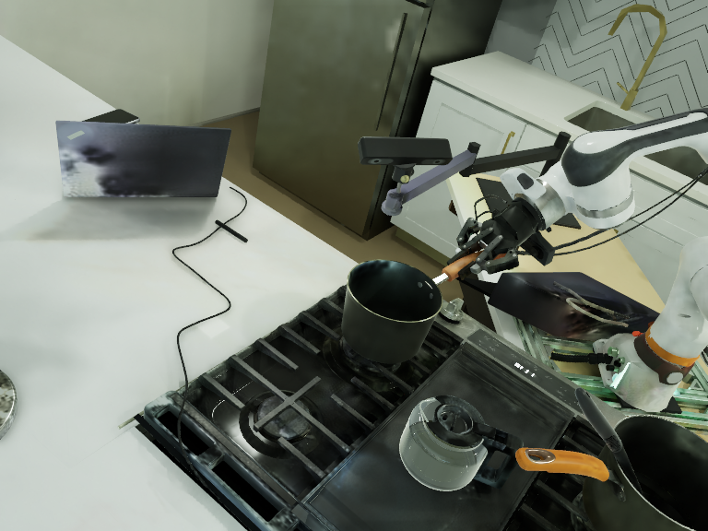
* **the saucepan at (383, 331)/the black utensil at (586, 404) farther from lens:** The saucepan.
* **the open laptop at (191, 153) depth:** 1.26m.
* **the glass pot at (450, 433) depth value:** 0.84m.
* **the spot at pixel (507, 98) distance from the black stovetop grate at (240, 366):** 1.87m.
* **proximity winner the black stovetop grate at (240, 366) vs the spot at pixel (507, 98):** The black stovetop grate at (240, 366).
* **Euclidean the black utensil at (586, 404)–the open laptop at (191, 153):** 0.90m.
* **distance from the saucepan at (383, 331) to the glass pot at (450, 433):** 0.22m.
